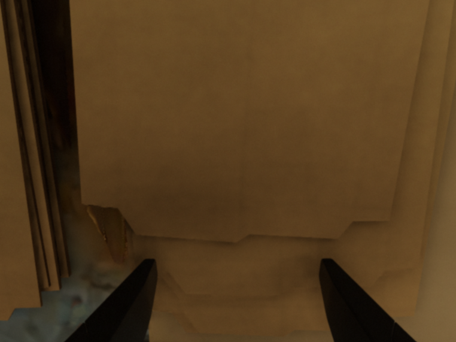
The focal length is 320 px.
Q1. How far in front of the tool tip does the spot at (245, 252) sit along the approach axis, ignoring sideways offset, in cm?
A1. Estimated 0.7 centimetres.

